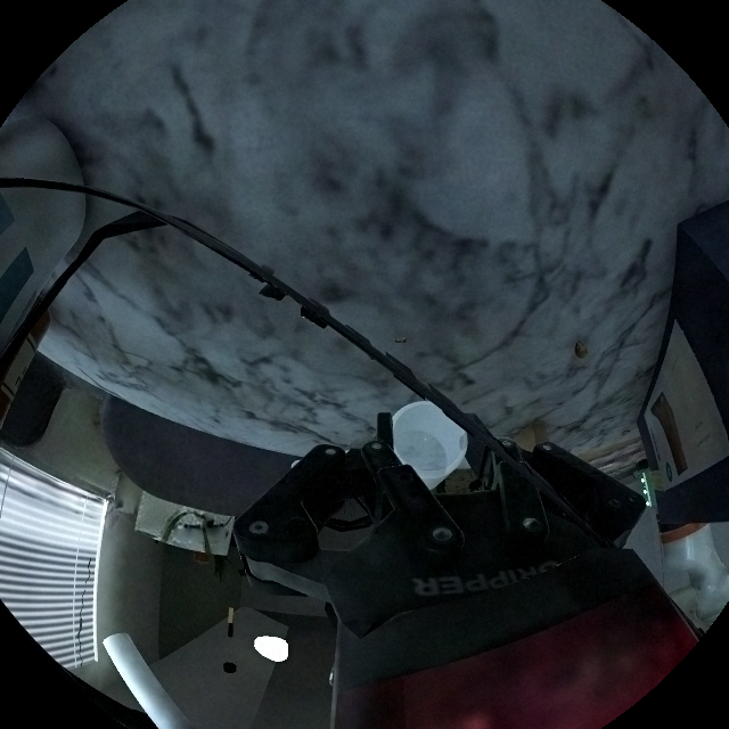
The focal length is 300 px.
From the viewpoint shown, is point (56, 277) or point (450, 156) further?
point (56, 277)

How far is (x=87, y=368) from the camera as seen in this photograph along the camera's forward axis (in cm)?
15.9

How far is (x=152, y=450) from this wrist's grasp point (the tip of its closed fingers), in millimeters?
482

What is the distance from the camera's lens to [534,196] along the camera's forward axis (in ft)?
0.237

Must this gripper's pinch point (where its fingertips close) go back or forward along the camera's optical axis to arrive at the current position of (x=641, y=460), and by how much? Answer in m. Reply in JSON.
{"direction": "forward", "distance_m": 0.207}

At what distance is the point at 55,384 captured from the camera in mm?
742

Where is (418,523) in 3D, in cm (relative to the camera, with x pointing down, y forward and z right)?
(4.0, 6.8, 1.4)

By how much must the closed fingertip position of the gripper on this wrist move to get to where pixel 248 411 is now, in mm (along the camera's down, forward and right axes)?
(-2, 32, -115)

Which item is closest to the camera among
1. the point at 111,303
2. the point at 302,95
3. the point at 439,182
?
the point at 302,95

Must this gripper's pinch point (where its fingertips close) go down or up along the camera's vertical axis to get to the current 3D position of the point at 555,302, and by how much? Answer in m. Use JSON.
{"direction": "up", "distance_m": 0.062}

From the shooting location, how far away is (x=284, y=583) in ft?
0.217

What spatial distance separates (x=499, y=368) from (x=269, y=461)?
0.492 m

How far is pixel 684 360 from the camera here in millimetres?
94

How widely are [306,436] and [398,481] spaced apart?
0.514 ft

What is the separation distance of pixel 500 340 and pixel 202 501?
53.4 cm

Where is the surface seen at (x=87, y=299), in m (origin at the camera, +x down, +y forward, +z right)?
(-0.034, 0.104, -0.143)

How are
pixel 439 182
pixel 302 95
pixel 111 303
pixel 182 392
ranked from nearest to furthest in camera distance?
pixel 302 95
pixel 439 182
pixel 111 303
pixel 182 392

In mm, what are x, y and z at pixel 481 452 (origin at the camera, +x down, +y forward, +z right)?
(42, 130, 55)

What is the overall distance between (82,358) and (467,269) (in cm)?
24.6

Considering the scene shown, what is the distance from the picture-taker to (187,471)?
0.440 meters

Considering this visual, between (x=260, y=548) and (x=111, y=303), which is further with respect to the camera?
(x=111, y=303)

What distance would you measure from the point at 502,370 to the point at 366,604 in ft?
0.441

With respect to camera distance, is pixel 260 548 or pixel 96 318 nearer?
pixel 260 548

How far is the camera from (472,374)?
0.504ft

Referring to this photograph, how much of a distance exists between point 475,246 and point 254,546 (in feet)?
0.368

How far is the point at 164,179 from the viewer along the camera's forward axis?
67 millimetres

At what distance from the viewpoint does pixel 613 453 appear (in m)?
0.410
